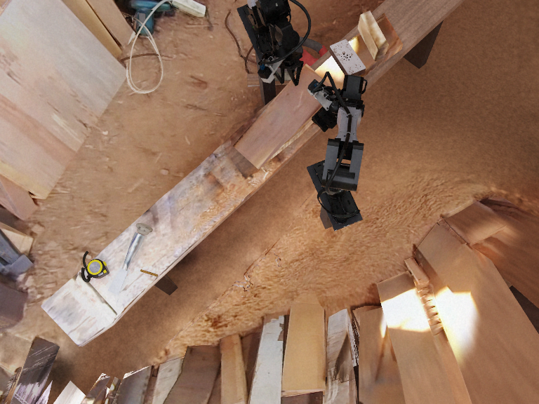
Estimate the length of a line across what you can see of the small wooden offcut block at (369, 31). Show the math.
Real size: about 16.0 cm
Edges: (360, 14), (384, 57)
Size in pixels = sqrt((384 - 360)^2 + (57 - 14)^2) = 49 px
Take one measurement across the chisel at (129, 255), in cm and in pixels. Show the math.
Real size: about 19.9 cm
Edges: (112, 293), (140, 234)
Size in pixels = sqrt((140 - 112)^2 + (293 - 234)^2) = 65 px
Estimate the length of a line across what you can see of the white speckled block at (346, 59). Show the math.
Real size: about 6.9 cm
Edges: (338, 65), (356, 53)
Size in pixels = sqrt((356 - 338)^2 + (65 - 53)^2) = 22 px
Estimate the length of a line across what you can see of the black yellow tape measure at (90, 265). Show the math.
Real size: about 7.1 cm
Edges: (81, 268), (104, 261)
Size in pixels = sqrt((104 - 81)^2 + (268 - 261)^2) = 24 px
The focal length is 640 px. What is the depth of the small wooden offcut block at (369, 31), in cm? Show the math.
Depth = focal length * real size / size in pixels = 640 * 16.0 / 49 = 209.0 cm
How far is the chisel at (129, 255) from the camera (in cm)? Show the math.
Depth = focal length * real size / size in pixels = 640 * 19.9 / 65 = 195.9 cm
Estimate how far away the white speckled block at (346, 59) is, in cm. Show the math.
Depth = focal length * real size / size in pixels = 640 * 6.9 / 22 = 200.7 cm
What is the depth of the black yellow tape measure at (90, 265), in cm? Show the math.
Depth = focal length * real size / size in pixels = 640 * 7.1 / 24 = 189.3 cm
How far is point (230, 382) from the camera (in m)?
1.775
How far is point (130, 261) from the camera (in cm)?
196.8
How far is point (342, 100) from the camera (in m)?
1.734
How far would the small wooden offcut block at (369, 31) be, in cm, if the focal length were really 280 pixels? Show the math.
Depth = focal length * real size / size in pixels = 280 * 16.0 / 49 = 91.4 cm
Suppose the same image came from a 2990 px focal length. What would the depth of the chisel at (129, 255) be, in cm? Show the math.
Depth = focal length * real size / size in pixels = 2990 * 19.9 / 65 = 915.4 cm
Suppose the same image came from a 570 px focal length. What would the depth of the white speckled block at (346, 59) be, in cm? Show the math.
Depth = focal length * real size / size in pixels = 570 * 6.9 / 22 = 178.8 cm
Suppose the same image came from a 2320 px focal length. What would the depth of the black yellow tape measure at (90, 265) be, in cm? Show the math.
Depth = focal length * real size / size in pixels = 2320 * 7.1 / 24 = 686.3 cm
